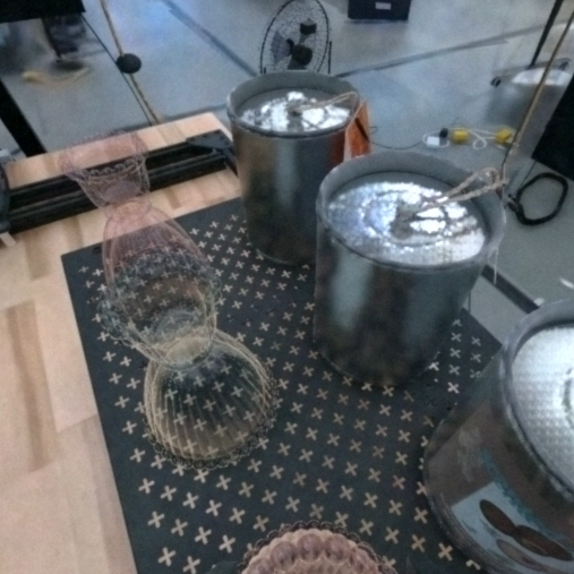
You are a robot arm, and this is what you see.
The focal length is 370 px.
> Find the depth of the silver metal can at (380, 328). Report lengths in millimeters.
160 millimeters
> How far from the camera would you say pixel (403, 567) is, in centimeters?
14.3 centimeters
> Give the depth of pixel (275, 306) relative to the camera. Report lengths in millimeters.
239 millimeters
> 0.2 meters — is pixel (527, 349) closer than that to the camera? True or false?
true
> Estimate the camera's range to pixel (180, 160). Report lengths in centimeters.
61.4 centimeters
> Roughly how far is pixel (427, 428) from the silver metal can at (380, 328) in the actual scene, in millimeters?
65 millimeters
